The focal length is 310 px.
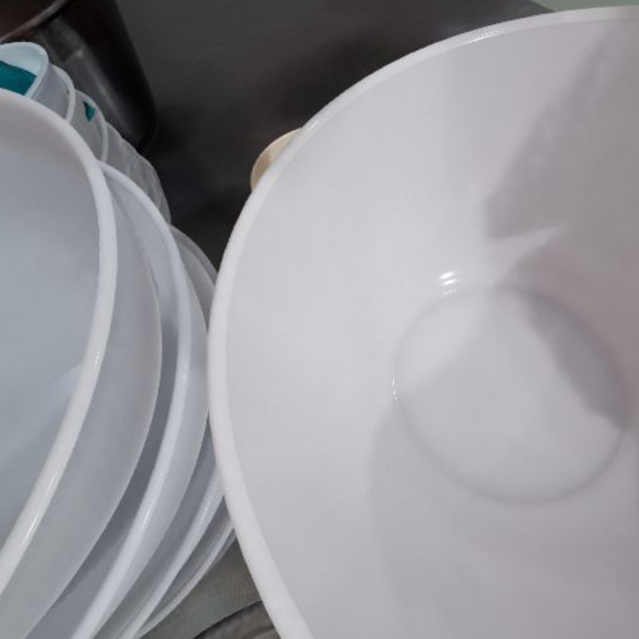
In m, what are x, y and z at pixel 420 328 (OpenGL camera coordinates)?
(0.026, -0.003, -0.075)

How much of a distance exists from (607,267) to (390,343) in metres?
0.050

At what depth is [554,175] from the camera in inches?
2.39

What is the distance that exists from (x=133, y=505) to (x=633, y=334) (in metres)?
0.152

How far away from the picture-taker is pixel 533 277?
7.2 cm

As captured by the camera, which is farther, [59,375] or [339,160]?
[59,375]

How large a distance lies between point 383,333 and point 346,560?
4.8 cm

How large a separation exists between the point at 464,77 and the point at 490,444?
2.69 inches

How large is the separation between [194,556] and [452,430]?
0.134 m

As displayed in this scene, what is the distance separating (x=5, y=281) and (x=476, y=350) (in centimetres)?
17.3

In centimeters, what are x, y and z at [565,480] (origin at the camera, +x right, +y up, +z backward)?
(4.9, -3.2, -5.6)

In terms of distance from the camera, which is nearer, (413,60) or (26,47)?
(413,60)

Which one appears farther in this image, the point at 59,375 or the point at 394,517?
the point at 59,375

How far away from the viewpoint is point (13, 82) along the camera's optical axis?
199mm

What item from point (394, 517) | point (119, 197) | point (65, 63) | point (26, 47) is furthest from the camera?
point (65, 63)

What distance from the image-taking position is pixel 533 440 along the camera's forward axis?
0.198 feet

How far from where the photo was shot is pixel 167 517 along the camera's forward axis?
0.243ft

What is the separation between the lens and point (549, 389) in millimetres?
64

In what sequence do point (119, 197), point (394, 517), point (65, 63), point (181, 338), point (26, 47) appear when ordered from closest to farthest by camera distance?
point (394, 517), point (181, 338), point (119, 197), point (26, 47), point (65, 63)

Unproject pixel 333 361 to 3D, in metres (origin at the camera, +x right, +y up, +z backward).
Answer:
(0.003, -0.009, -0.060)

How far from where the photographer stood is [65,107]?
17.4 centimetres

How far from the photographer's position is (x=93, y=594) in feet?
0.291

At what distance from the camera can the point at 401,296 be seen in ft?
0.246
